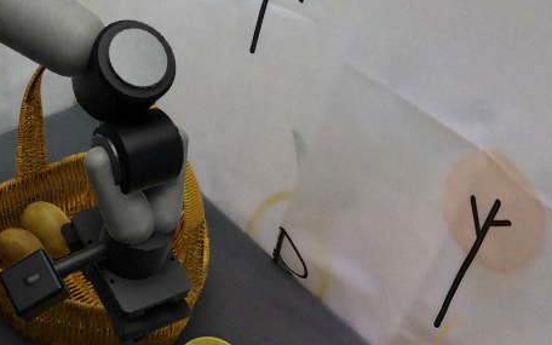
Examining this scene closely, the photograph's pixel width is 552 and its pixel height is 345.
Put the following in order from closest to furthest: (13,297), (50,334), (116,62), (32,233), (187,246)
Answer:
(116,62)
(13,297)
(187,246)
(50,334)
(32,233)

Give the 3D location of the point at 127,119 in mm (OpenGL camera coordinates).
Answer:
(-110, 39, -673)

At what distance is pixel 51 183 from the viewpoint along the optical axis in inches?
40.43

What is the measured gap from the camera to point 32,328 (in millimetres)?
917

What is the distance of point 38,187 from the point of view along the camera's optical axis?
1.014 metres

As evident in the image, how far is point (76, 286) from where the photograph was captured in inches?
38.89

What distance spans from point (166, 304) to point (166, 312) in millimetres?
14

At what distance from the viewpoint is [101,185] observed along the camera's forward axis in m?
0.670

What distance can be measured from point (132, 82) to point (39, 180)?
1.352ft

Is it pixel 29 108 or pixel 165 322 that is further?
pixel 29 108

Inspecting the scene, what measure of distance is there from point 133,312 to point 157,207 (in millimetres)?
89

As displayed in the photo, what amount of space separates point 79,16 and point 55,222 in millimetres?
389

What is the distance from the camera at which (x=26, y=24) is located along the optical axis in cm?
62.5

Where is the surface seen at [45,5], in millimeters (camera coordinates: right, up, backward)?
(-160, 116, -628)

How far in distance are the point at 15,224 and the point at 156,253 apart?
359 mm

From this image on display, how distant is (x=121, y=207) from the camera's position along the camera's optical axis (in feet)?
2.227

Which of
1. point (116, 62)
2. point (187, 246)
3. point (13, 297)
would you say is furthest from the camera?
point (187, 246)

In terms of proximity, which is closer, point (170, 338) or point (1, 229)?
point (170, 338)

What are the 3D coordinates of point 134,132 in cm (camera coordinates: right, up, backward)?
(-10.3, 2.9, -66.3)

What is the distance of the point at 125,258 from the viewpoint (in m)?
0.711

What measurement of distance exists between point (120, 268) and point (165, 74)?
167 millimetres

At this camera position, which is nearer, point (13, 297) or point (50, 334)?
point (13, 297)

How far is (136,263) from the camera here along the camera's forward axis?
2.347 feet
